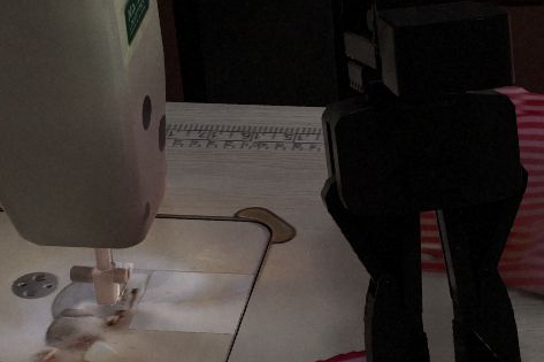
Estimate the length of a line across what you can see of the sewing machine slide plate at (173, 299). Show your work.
True size ≈ 5.5 cm
Edge pixels: (141, 299), (244, 304)
Size in the image = √((244 − 141)² + (304 − 299)²) = 103 px
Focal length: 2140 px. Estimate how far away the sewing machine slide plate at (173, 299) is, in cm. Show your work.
Distance = focal length × true size / size in the image = 2140 × 5.5 / 103 = 114.3 cm
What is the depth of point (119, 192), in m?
1.013
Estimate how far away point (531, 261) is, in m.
1.122
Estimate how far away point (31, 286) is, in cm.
112.8
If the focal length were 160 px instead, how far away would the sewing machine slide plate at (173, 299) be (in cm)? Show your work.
Distance = focal length × true size / size in the image = 160 × 5.5 / 103 = 8.5 cm
